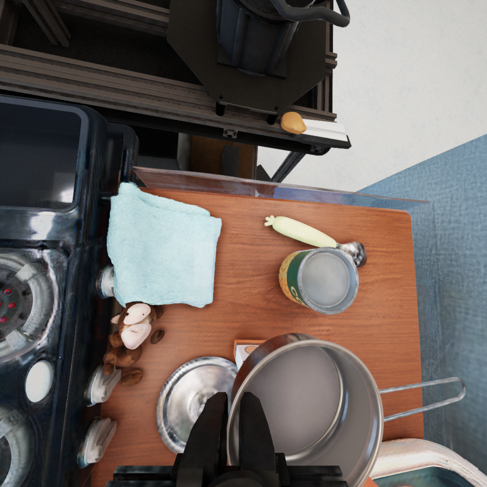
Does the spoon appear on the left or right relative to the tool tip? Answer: right
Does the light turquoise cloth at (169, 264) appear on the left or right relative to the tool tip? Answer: left
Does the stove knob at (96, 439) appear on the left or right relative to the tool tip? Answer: left
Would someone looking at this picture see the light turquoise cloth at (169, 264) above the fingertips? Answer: yes
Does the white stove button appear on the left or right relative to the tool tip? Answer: left
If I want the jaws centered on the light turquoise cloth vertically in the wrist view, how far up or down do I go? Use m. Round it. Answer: up: 0.09 m
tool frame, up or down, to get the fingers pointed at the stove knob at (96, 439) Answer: down
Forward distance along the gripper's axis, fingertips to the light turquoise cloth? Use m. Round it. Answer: roughly 0.08 m
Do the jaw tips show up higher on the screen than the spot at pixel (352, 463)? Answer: yes
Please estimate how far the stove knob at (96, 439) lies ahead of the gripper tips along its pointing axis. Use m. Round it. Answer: roughly 0.05 m
